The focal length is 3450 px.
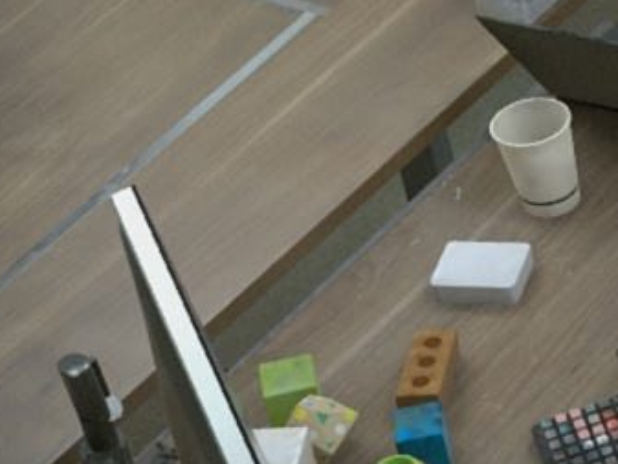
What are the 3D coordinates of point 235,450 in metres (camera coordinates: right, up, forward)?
(-0.058, -0.174, 2.751)

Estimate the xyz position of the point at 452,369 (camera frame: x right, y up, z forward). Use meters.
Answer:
(0.146, -0.140, 3.518)

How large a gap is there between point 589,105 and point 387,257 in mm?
318

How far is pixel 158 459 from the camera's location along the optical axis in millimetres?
3494

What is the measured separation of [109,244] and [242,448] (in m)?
1.037

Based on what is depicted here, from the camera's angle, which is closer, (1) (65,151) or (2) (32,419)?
(2) (32,419)

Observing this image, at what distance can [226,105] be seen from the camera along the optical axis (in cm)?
392.9

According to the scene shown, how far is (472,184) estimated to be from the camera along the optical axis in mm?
3795

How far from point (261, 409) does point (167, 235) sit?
0.282 metres

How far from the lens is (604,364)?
349.6 centimetres

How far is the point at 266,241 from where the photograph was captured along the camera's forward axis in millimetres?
3702

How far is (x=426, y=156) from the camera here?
4372 mm

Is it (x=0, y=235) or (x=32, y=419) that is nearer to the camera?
(x=32, y=419)

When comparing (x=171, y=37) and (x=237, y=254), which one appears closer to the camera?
(x=237, y=254)

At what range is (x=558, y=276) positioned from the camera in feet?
11.907

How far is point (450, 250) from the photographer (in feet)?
12.025

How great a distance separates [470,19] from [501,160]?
0.723 feet
